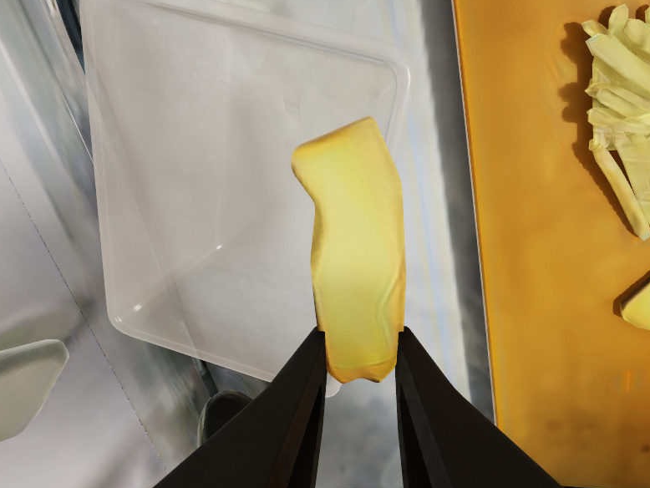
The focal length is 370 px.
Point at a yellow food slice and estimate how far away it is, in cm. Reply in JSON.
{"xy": [366, 221], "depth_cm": 8.3}
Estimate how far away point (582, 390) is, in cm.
20.5
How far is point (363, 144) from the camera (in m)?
0.075
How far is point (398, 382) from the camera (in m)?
0.097
